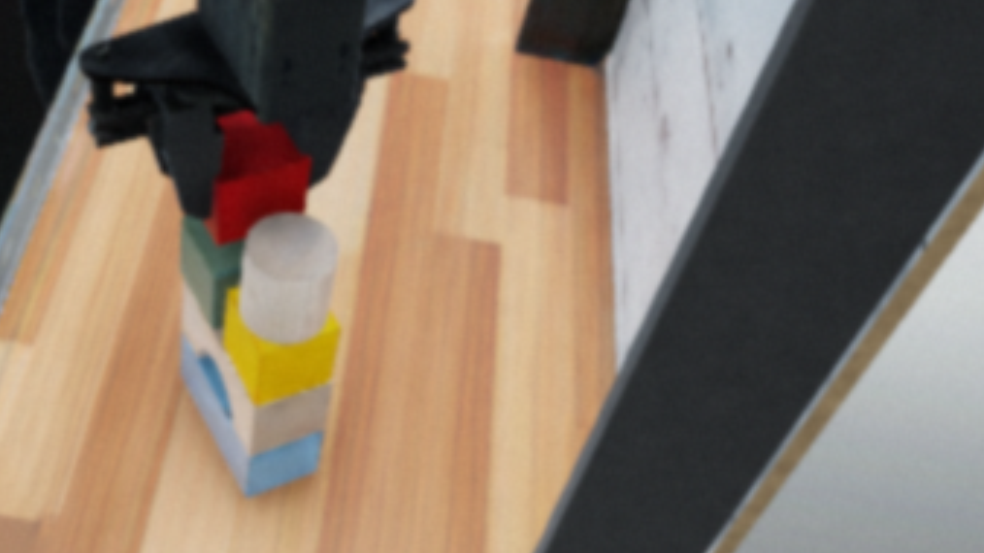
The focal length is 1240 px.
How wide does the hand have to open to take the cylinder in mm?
28mm
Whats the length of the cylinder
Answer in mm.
41mm
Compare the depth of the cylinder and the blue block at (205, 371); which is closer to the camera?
the cylinder
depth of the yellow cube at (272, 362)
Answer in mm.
387mm
